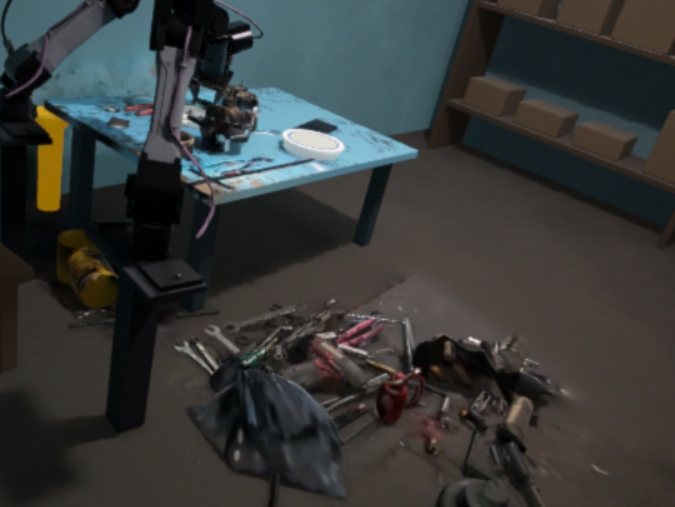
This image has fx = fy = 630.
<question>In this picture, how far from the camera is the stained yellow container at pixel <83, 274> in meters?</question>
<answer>around 1.42 m</answer>
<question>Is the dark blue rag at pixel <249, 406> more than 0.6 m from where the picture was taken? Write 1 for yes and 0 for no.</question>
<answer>1</answer>
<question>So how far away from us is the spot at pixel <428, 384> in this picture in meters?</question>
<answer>around 1.48 m</answer>
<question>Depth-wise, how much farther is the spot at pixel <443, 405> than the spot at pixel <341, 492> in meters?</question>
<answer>around 0.28 m</answer>
